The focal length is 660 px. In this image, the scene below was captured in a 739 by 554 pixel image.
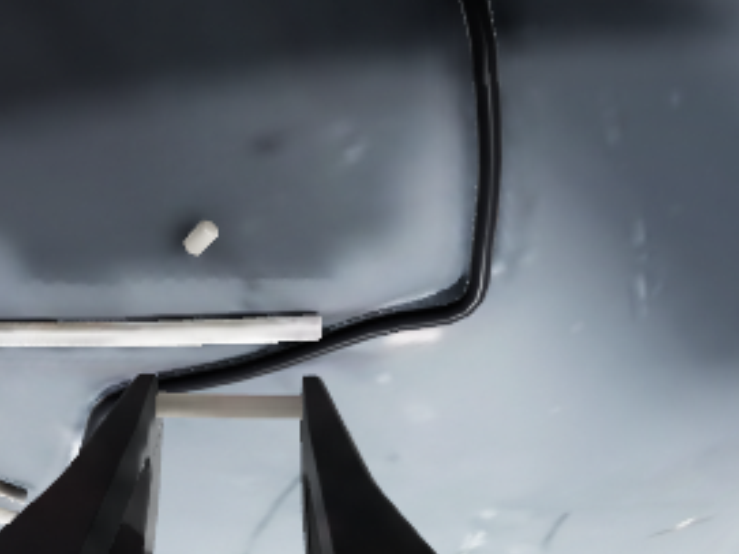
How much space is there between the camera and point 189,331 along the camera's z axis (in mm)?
149

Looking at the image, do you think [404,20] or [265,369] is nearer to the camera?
[404,20]

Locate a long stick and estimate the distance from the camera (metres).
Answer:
(211, 331), 0.149 metres

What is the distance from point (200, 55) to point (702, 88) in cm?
10.5

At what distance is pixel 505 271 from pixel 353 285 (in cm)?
3.6

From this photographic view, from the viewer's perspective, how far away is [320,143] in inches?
4.96

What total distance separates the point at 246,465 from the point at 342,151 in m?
0.111

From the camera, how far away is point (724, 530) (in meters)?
0.286

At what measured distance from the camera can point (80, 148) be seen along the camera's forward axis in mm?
120

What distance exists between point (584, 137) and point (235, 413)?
8.9 cm

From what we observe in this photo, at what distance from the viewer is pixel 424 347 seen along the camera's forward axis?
0.167m

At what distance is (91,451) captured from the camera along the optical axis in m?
0.086

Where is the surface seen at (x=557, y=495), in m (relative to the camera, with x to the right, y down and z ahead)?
(0.070, 0.080, 0.228)

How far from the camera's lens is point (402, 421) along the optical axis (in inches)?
7.34

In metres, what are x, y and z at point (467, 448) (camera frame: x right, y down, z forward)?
(0.031, 0.053, 0.200)

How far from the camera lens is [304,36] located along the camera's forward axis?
0.111m
